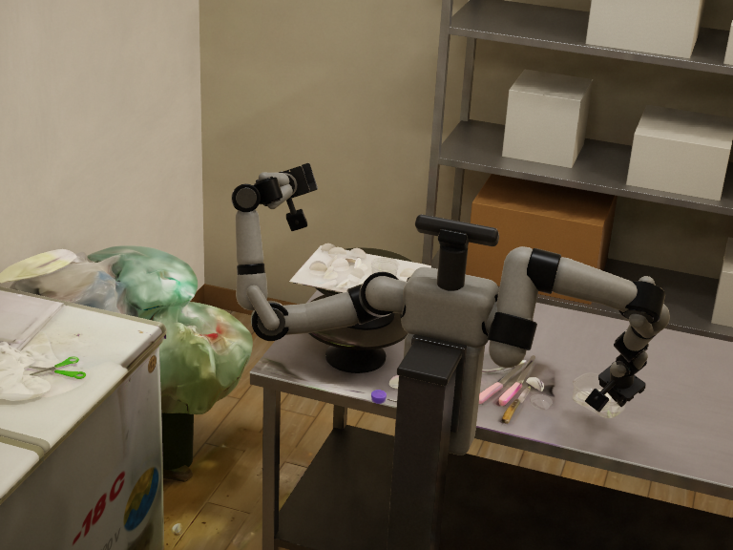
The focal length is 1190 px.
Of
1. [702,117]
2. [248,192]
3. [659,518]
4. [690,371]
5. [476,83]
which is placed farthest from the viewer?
[476,83]

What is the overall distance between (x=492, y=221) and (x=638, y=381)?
1.26 meters

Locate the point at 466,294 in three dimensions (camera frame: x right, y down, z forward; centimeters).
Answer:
(21.2, 4.2, 253.7)

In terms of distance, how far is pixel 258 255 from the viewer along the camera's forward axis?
268.4cm

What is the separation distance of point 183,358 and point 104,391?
690 mm

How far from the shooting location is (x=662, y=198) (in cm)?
381.9

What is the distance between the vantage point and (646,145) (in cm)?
380.3

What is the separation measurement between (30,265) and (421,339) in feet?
5.03

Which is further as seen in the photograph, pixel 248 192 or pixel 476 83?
pixel 476 83

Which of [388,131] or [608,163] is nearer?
[608,163]

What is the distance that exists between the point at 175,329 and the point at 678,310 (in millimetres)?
1707

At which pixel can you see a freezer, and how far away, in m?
(73, 325), 3.307 m

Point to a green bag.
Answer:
[166, 272]

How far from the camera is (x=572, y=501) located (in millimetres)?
3721

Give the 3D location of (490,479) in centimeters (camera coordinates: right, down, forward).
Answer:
(39.4, 65.3, 380.0)

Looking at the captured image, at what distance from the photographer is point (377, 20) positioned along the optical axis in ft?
14.20

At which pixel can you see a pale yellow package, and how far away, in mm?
(34, 263), 3614 mm

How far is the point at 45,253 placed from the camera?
3.67 m

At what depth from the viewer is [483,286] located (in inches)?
100.86

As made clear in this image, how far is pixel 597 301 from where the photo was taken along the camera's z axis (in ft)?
8.26
